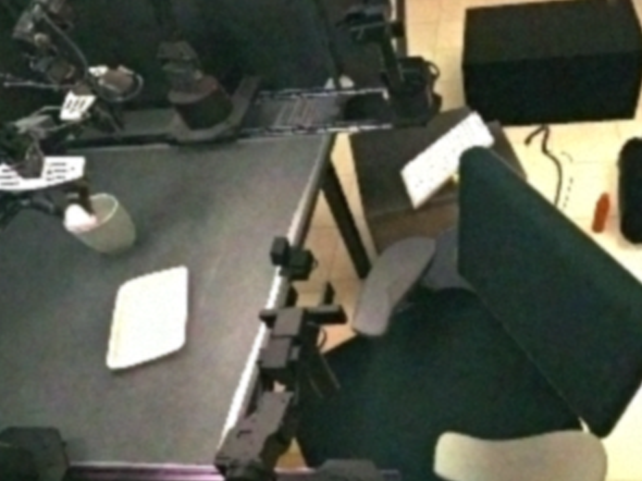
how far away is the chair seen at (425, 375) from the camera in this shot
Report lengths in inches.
38.7 inches.
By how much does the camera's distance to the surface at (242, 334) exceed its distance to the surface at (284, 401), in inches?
17.5 inches.
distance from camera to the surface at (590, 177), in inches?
75.0 inches.
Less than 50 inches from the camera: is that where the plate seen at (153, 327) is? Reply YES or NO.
YES.
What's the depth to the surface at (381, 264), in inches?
41.7 inches.
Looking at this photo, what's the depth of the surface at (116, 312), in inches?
41.7 inches.
